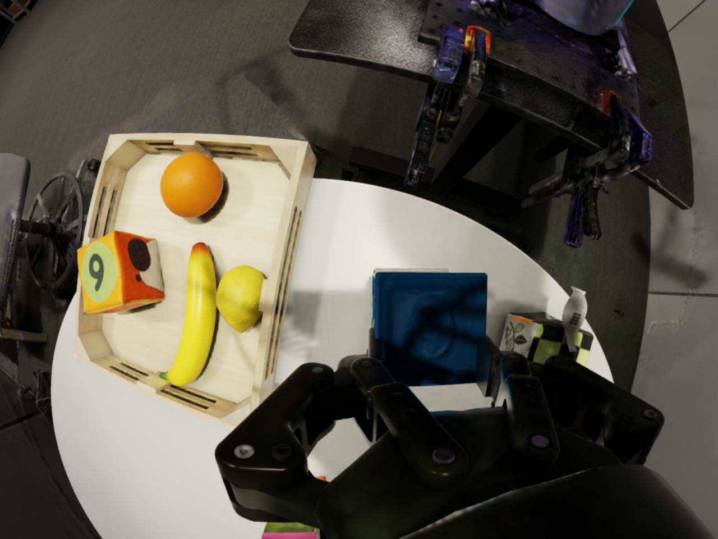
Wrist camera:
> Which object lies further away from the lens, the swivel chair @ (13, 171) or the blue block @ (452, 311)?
the swivel chair
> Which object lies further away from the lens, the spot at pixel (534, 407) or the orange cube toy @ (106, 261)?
the orange cube toy @ (106, 261)
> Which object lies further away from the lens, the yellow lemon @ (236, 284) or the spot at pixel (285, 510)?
the yellow lemon @ (236, 284)
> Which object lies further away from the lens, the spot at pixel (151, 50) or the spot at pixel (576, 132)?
the spot at pixel (151, 50)
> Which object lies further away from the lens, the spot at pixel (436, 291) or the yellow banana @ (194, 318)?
the yellow banana @ (194, 318)
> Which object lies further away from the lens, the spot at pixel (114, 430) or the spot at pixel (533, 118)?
the spot at pixel (114, 430)
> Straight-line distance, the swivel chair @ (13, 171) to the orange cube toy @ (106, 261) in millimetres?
They're about 892 mm apart.
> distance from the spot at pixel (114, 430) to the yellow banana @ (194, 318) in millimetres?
Around 288 mm.
